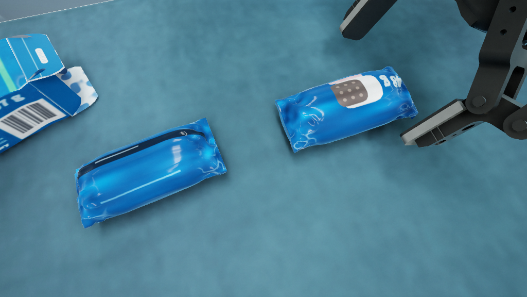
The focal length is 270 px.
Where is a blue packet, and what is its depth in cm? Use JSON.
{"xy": [339, 113], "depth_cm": 18.5}
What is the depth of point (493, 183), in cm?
20.3
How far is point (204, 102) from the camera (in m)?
0.24
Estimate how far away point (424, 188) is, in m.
0.20
